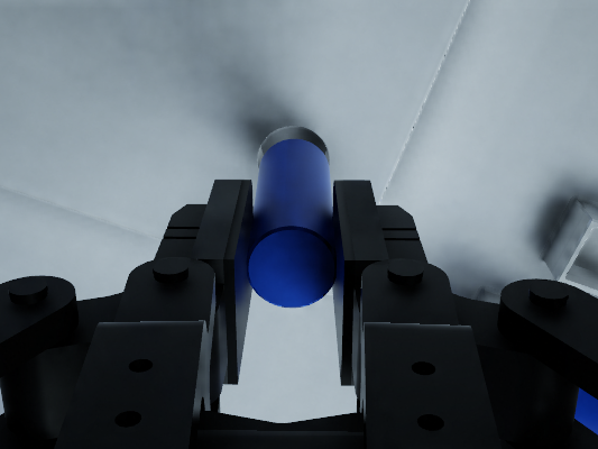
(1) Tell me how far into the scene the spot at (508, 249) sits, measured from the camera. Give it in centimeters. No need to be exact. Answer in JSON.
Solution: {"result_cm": 22}
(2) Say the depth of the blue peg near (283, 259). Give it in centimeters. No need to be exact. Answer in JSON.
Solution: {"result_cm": 14}
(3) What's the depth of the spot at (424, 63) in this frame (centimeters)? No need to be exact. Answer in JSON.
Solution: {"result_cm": 19}
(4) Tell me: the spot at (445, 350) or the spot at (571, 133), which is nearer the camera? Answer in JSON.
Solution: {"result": "spot at (445, 350)"}
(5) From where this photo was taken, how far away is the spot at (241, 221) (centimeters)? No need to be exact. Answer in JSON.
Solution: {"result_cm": 14}
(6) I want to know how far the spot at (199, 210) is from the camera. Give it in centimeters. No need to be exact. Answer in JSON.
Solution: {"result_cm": 15}
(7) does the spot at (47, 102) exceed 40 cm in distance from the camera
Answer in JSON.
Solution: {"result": false}
